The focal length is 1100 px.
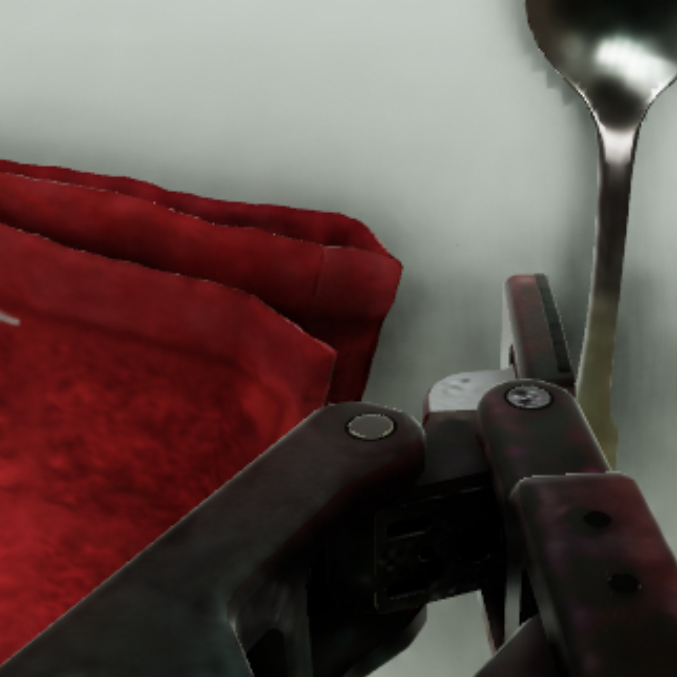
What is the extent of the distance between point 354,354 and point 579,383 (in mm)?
40

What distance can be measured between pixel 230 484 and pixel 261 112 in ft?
0.263

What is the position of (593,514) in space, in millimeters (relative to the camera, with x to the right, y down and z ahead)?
(23, 15, 96)

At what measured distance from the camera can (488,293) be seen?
0.186 meters

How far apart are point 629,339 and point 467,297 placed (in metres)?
0.030

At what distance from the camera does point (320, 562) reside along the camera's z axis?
0.130 m

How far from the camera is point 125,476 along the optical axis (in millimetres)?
170

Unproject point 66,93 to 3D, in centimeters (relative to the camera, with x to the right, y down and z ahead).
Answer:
(-4.2, -3.8, 17.4)

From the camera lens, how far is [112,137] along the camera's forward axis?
0.177 metres

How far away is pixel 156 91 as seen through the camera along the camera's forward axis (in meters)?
0.173

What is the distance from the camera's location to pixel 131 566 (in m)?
0.099

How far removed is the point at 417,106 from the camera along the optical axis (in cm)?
17.2

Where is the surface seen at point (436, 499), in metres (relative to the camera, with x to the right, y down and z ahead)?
(0.011, 0.017, 0.118)

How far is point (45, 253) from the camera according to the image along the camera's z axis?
15.4 centimetres

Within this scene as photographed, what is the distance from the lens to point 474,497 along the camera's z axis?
120 mm
